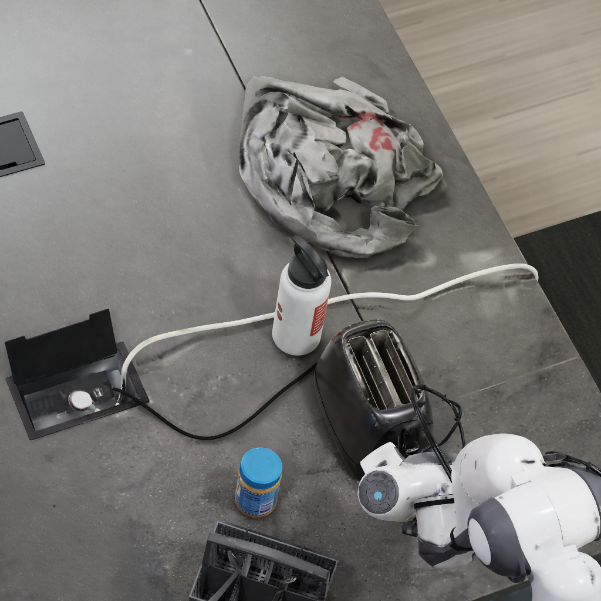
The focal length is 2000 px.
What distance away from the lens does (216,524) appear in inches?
132.88

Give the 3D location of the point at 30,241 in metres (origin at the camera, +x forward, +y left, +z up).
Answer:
(3.784, 0.511, 0.112)

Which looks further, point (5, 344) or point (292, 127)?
point (292, 127)

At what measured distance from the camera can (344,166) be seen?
386.8 centimetres

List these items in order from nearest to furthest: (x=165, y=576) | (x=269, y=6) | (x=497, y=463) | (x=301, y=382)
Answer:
(x=497, y=463), (x=165, y=576), (x=301, y=382), (x=269, y=6)

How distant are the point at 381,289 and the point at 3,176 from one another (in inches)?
29.91

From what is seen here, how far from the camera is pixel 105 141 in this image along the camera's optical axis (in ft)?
12.879

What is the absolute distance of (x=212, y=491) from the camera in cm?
353.7

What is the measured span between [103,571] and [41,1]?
4.205 feet

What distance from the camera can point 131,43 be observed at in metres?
4.063

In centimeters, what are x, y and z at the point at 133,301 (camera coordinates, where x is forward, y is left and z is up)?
(373.4, 31.2, -0.2)

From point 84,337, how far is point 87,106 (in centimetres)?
56.4

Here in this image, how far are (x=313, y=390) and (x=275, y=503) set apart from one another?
0.255m

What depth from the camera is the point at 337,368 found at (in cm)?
351.7

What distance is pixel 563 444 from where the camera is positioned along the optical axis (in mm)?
3655

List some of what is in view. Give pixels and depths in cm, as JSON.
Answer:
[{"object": "white water bottle", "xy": [303, 313], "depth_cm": 357.3}, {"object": "black cable", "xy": [250, 419], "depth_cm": 361.1}, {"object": "crumpled grey cloth", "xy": [299, 155], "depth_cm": 382.2}]

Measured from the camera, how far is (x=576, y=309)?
195.82 inches

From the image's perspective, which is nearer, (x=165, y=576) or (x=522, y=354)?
(x=165, y=576)
